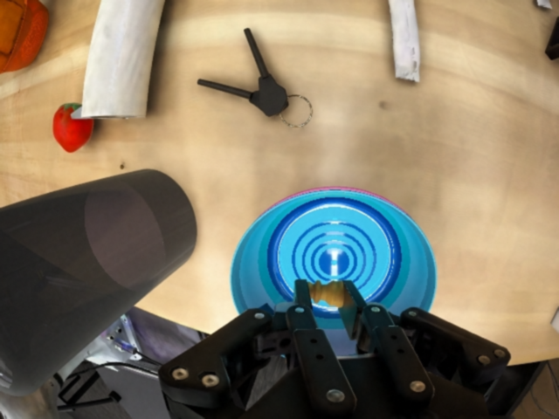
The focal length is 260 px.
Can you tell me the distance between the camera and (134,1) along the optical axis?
12.4 cm

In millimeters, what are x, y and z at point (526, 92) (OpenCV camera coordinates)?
(190, -90, 123)

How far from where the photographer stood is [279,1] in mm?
148

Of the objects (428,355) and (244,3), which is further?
(244,3)

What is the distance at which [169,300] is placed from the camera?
0.236 m

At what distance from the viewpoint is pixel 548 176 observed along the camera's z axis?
133 mm

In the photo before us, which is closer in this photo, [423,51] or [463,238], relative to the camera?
[423,51]

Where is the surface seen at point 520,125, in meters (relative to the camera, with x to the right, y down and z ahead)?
(0.182, -0.064, 0.132)

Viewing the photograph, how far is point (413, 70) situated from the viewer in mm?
138

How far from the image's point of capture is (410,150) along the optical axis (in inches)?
6.24

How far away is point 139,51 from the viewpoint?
0.475ft

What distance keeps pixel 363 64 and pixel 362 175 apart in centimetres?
7.6

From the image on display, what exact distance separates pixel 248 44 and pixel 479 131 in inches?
6.97

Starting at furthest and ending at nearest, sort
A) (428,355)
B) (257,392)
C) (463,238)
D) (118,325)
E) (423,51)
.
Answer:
(257,392) → (118,325) → (463,238) → (423,51) → (428,355)

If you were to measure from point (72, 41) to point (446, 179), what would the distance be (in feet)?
1.290

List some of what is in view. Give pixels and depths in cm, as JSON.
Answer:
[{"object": "white cardboard roll", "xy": [114, 68], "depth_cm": 13.6}, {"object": "long white strip", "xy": [401, 15], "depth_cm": 12.3}, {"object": "dark grey bottle", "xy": [111, 241], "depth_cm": 11.7}]

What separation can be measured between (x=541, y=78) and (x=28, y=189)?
23.73 inches

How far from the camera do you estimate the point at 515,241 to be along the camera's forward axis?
0.503 feet
